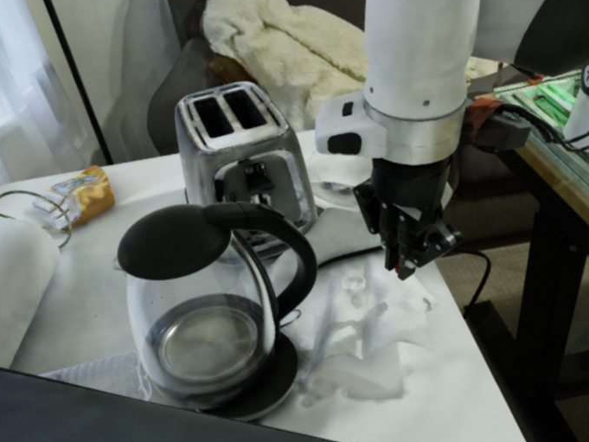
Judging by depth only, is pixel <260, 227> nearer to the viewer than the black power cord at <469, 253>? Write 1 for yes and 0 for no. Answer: 1
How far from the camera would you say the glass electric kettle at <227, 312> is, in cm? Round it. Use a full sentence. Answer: The image puts the glass electric kettle at <227, 312> at a depth of 54 centimeters.
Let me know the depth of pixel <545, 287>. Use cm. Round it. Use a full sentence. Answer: The image puts pixel <545, 287> at a depth of 105 centimeters.
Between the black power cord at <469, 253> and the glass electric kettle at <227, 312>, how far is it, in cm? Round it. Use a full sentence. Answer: The glass electric kettle at <227, 312> and the black power cord at <469, 253> are 42 centimeters apart.
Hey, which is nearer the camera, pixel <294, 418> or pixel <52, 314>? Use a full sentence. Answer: In the depth comparison of pixel <294, 418> and pixel <52, 314>, the closer one is pixel <294, 418>.
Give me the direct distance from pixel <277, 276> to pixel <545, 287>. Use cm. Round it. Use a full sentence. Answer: In the real scene, pixel <277, 276> and pixel <545, 287> are separated by 59 centimeters, point to point.
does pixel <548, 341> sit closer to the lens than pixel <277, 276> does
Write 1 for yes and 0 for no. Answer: 0
